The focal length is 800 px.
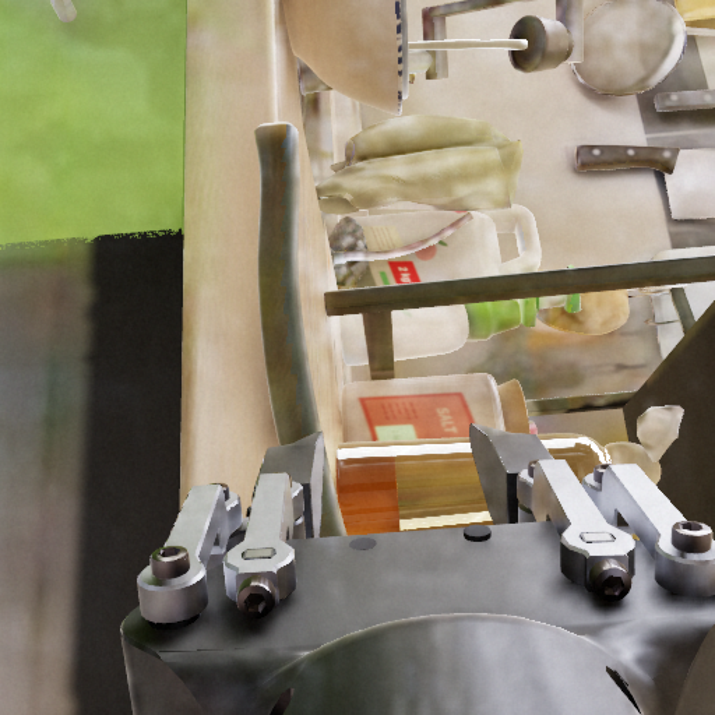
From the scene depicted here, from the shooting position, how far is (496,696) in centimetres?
7.7

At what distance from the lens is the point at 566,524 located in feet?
0.43

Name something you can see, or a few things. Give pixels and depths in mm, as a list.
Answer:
- knife (664, 101): 1016 mm
- cleaver (675, 165): 982 mm
- olive green dish cloth (437, 168): 795 mm

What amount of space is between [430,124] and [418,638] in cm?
78.0

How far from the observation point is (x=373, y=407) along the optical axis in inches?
25.61

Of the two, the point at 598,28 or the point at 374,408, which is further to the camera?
the point at 598,28

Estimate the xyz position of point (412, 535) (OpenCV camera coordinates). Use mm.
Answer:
(10, 31, 141)

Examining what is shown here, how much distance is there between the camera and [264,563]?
0.392 feet

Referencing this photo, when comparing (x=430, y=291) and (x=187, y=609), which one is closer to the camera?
(x=187, y=609)

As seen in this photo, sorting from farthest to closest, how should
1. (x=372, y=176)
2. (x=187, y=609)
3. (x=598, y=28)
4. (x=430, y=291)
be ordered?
(x=598, y=28), (x=372, y=176), (x=430, y=291), (x=187, y=609)

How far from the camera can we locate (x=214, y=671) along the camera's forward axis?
10.7 cm

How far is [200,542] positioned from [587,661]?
6.4 cm

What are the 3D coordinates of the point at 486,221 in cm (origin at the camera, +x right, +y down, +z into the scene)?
(14.3, -15.1, 88.2)

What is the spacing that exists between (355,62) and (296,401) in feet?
0.78

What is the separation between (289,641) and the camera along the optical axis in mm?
111

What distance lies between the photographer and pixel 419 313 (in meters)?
0.73

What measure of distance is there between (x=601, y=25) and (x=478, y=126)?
1.256ft

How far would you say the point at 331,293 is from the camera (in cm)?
57.3
